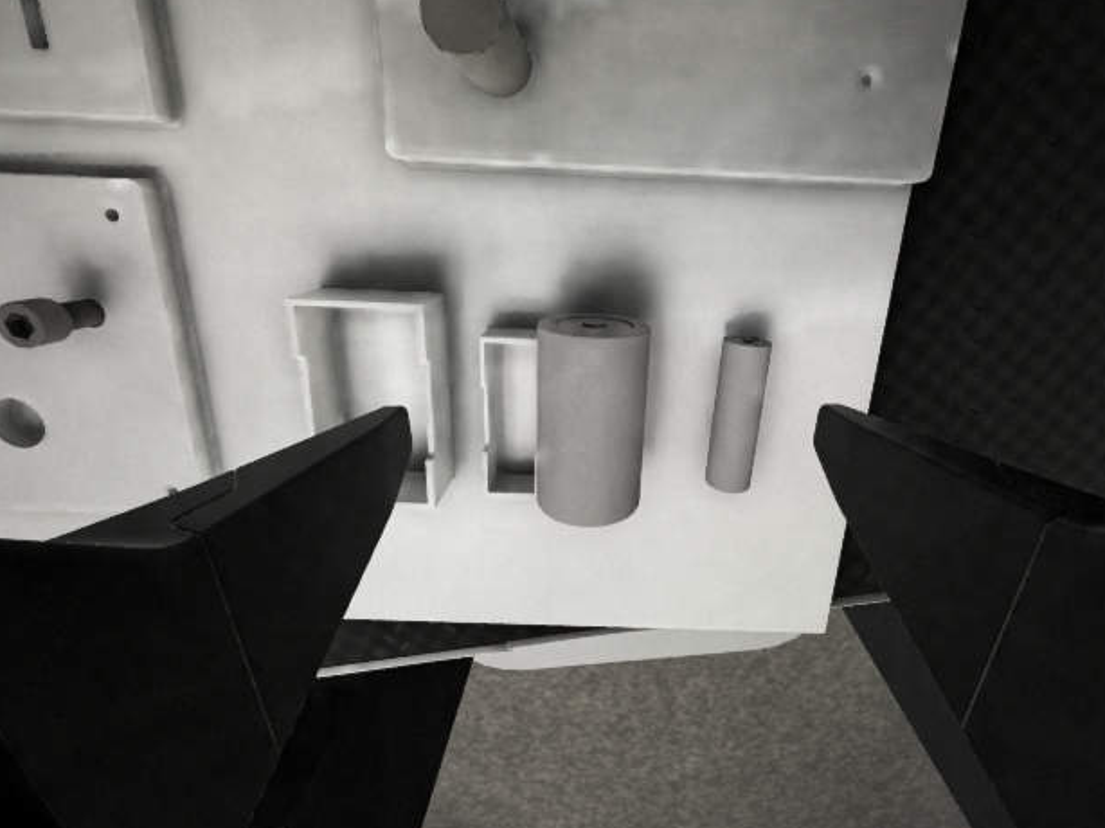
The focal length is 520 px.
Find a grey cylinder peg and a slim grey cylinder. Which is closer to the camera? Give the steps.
Grey cylinder peg: pixel (494, 47), depth ≈ 10.3 cm
Slim grey cylinder: pixel (729, 436), depth ≈ 16.3 cm
Comparison: 10.3 < 16.3
Closer to the camera: grey cylinder peg
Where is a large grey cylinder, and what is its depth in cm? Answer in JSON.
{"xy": [610, 366], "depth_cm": 13.8}
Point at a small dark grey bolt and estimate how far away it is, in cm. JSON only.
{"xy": [45, 315], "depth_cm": 14.0}
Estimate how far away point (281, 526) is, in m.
0.068
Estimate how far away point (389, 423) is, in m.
0.096
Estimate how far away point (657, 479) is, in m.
0.183
